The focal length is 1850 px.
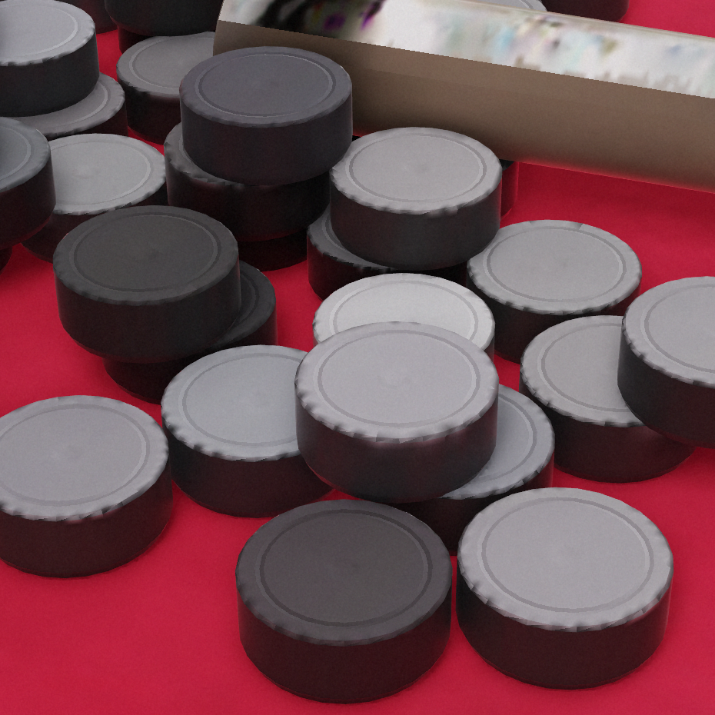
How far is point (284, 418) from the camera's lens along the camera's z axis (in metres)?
0.328

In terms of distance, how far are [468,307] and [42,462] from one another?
0.089 metres

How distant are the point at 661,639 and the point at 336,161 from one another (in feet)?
0.408

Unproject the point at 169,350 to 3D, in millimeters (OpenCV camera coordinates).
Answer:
(-34, -1, 340)

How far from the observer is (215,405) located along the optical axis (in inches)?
13.03

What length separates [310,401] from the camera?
0.309m

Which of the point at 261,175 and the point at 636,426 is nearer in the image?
the point at 636,426

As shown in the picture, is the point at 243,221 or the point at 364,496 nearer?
the point at 364,496

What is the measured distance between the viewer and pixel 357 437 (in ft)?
0.990

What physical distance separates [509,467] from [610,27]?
4.42 inches

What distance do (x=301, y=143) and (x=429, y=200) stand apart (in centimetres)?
2.7

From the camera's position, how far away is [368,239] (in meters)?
0.365

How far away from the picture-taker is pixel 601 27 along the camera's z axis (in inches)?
15.06

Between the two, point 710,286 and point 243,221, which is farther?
point 243,221

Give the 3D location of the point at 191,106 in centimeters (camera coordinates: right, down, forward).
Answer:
(-3.3, -4.9, 36.5)

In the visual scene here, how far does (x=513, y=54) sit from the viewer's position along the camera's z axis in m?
0.381

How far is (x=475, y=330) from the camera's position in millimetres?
349
